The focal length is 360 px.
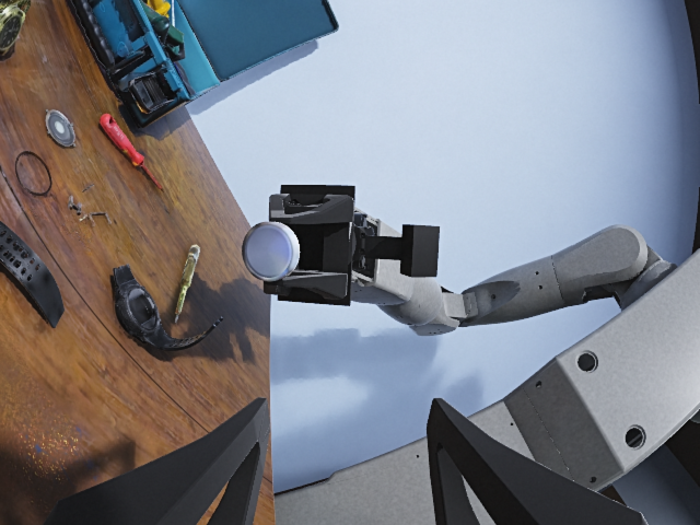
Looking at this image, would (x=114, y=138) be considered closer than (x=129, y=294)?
No

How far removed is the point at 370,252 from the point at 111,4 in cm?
47.2

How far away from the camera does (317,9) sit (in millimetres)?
635

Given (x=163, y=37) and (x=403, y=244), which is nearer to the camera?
(x=403, y=244)

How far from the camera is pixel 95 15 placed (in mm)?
308

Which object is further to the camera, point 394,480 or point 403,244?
point 394,480

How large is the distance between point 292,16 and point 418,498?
0.89 metres

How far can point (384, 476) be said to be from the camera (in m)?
0.42

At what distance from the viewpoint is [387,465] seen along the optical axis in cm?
43.3

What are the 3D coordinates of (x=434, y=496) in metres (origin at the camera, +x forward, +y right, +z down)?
(0.089, 0.025, 0.070)

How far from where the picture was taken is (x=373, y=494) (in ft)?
1.35

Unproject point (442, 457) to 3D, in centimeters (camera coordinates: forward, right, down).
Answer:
(9.2, 2.7, 5.7)

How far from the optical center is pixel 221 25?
592 mm

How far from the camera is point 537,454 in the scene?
37.0cm

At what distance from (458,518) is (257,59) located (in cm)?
79.6

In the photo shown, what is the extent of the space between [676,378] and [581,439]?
6.09 inches

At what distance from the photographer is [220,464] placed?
0.213ft
